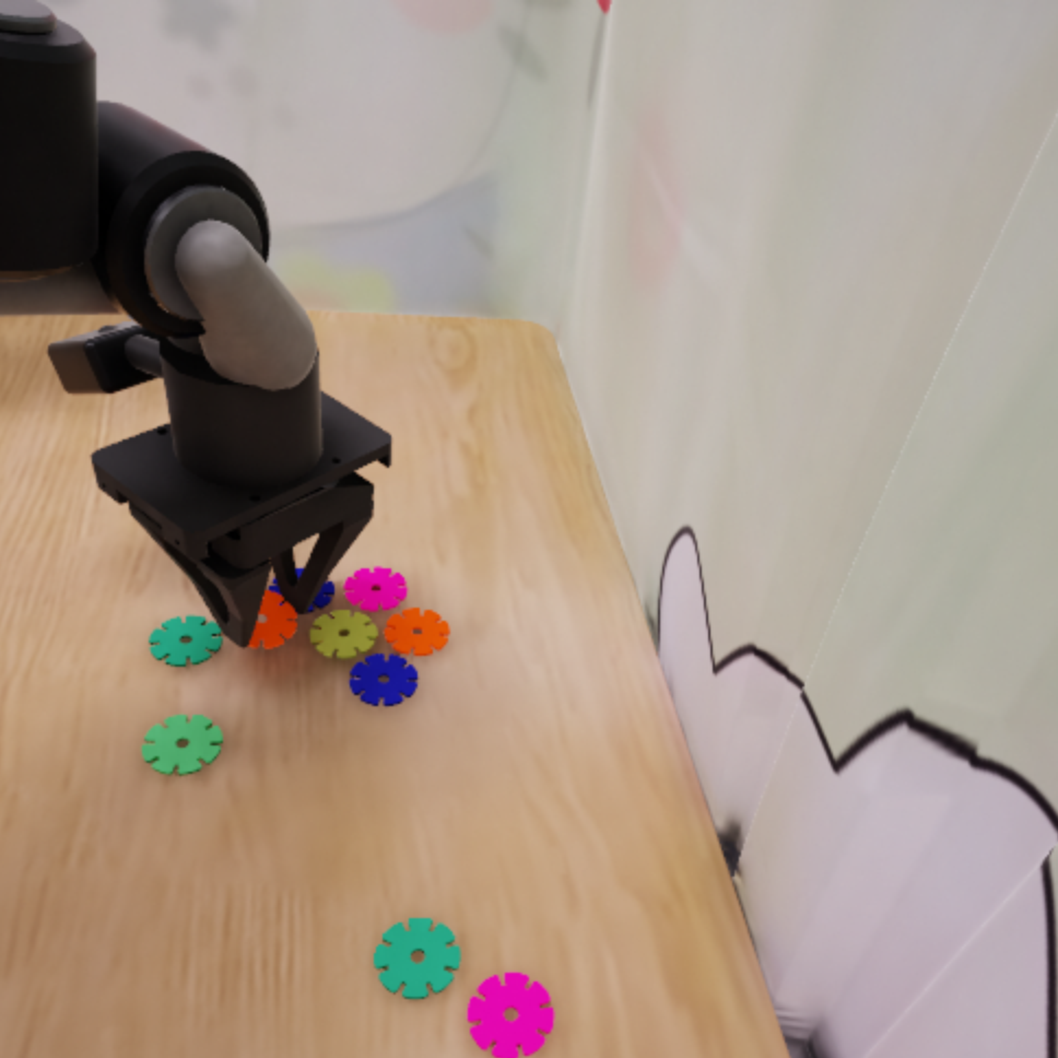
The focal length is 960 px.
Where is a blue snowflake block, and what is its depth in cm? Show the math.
Location: (370, 685)
Opposite edges: (350, 679), (416, 679)
Apparent size = 416 - 350 = 66 px
Real size ≈ 3.2 cm
Depth = focal length × real size / apparent size = 960 × 3.2 / 66 = 46.5 cm
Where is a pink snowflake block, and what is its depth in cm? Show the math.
Location: (501, 1037)
Opposite edges: (468, 1016), (555, 1016)
Apparent size = 555 - 468 = 87 px
Real size ≈ 3.3 cm
Depth = focal length × real size / apparent size = 960 × 3.3 / 87 = 36.4 cm
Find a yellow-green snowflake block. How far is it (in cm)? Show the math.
Location: (363, 645)
Opposite edges: (310, 633), (377, 633)
Apparent size = 377 - 310 = 67 px
Real size ≈ 3.3 cm
Depth = focal length × real size / apparent size = 960 × 3.3 / 67 = 47.3 cm
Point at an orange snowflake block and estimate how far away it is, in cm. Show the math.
Location: (401, 632)
Opposite edges: (385, 631), (450, 631)
Apparent size = 450 - 385 = 65 px
Real size ≈ 3.3 cm
Depth = focal length × real size / apparent size = 960 × 3.3 / 65 = 48.7 cm
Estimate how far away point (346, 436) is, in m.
0.408
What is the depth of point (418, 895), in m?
0.394
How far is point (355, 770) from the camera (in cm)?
43.1
